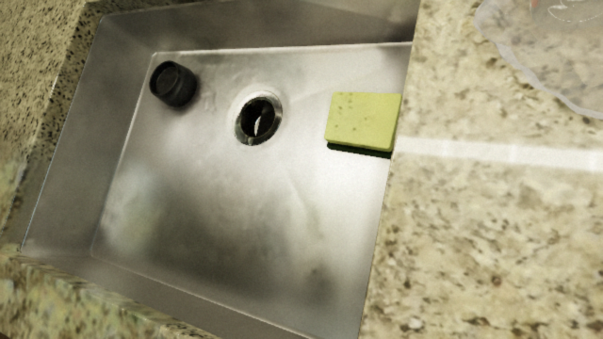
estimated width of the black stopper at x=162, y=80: 7.8 centimeters
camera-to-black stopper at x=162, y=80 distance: 60.0 centimeters
